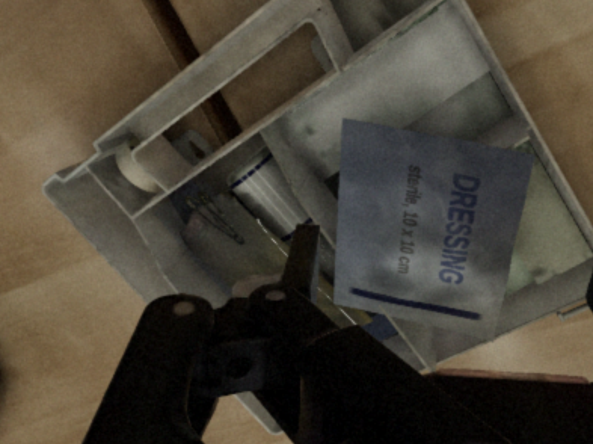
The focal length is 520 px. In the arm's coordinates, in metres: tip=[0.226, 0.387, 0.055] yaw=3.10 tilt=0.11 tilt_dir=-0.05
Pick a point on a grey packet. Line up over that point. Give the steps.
Grey packet: pixel (417, 262)
Where the gripper would land: (444, 174)
Gap right in the picture ≈ -0.007 m
Gap up in the picture ≈ -0.044 m
Picture right, in the arm's axes = (cos(yaw), sin(yaw)) = (cos(3.10), sin(3.10)) = (-0.999, 0.042)
Picture up, in the arm's axes = (-sin(yaw), cos(yaw)) = (-0.042, -0.999)
Move = gap right × picture right + gap up × picture up = -0.007 × (-0.999, 0.042) + (-0.044) × (-0.042, -0.999) = (0.009, 0.044) m
Goal = tip + move = (0.226, 0.387) + (0.009, 0.044) = (0.235, 0.431) m
Length of the move = √(0.009² + 0.044²) = 0.045 m
Lined up to begin with (within 0.02 m)? 0.045 ≥ 0.02, so no
